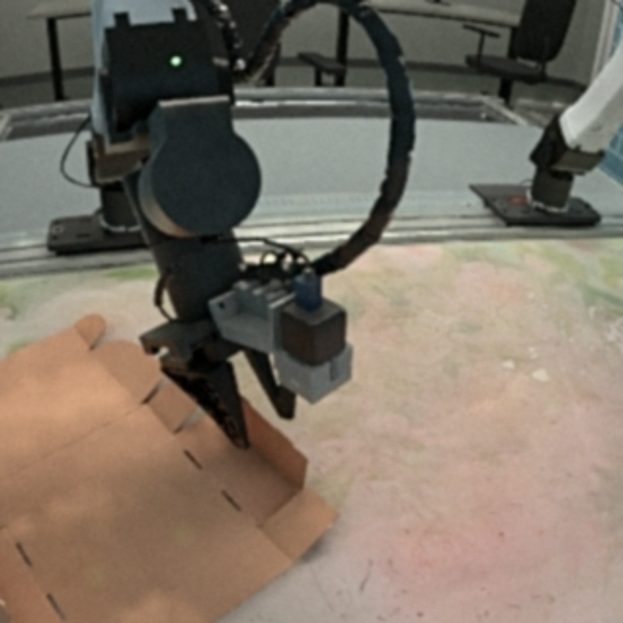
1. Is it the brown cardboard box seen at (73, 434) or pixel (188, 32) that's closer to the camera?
pixel (188, 32)
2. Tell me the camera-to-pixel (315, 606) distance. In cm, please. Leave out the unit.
34.1
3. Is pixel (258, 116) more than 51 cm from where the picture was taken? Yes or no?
Yes.
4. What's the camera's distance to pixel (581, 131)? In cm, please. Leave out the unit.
69.4
